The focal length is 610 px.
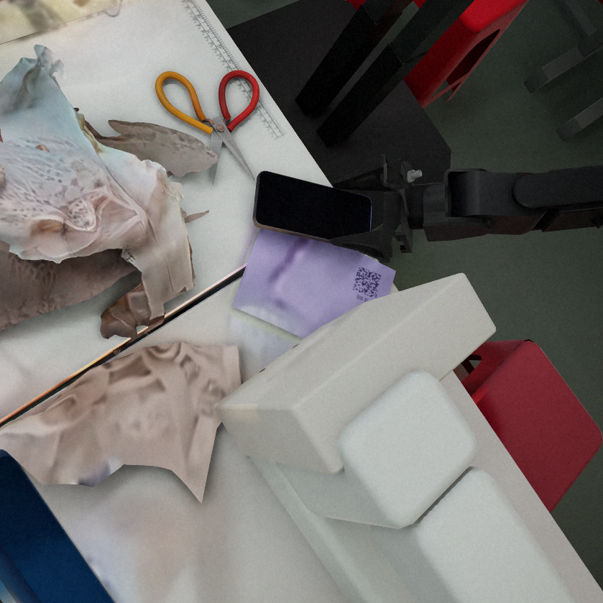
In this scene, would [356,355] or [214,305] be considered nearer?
[356,355]

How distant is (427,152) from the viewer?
5.412ft

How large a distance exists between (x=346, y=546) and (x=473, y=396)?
0.67 meters

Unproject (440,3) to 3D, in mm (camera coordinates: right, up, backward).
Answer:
(245, 523, -1085)

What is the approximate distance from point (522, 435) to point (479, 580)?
0.82 meters

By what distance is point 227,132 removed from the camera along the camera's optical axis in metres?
0.82

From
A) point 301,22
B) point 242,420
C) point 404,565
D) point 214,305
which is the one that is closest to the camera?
point 404,565

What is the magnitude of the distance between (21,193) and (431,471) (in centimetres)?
48.1

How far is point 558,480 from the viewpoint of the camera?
4.224ft

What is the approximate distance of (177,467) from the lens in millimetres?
678

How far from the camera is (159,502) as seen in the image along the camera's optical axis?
2.240 feet

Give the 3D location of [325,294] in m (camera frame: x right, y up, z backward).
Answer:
(0.032, 0.010, -0.826)

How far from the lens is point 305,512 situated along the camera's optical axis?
679 millimetres

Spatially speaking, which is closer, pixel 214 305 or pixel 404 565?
pixel 404 565

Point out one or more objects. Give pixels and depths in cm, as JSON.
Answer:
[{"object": "black phone", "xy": [287, 207], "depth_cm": 79.8}, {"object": "crumpled pinkish fabric", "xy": [141, 205], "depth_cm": 68.2}]

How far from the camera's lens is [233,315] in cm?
77.2

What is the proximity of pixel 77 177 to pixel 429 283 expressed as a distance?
387 mm

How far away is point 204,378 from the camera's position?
0.72m
